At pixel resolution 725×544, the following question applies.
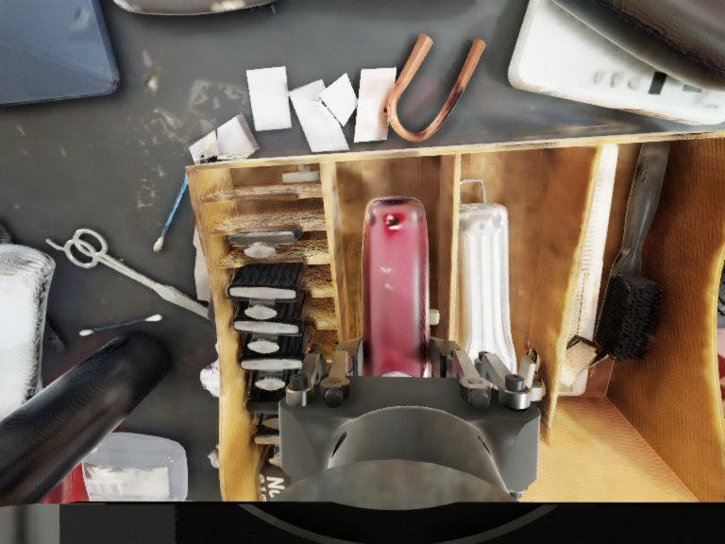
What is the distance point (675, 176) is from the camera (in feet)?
0.743

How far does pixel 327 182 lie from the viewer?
206 millimetres

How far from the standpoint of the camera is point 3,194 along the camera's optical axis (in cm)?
27.3

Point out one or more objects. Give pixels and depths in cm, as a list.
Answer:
- maroon hair clipper [386,222]: 19.2 cm
- black cylinder [114,388]: 26.3 cm
- small white packet [231,143]: 24.7 cm
- small black brush [636,297]: 24.3 cm

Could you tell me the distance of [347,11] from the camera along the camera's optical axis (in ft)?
0.709

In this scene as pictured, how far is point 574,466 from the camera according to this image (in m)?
0.248

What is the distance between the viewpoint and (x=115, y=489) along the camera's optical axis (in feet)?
1.123

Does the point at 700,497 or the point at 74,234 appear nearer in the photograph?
the point at 700,497

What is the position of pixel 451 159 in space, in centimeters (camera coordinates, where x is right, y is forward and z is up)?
(5.4, 20.5, 6.8)

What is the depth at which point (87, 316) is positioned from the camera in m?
0.312

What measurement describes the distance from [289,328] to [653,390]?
0.275 m

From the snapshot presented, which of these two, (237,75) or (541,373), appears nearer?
(237,75)

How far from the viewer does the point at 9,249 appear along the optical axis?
0.269 meters

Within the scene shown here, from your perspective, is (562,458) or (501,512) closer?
(501,512)

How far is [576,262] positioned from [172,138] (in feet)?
0.964

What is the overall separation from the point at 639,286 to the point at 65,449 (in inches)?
15.97

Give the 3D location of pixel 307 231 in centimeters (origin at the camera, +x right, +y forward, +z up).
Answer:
(-4.4, 26.8, 3.2)

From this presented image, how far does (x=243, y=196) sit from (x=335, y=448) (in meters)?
0.169
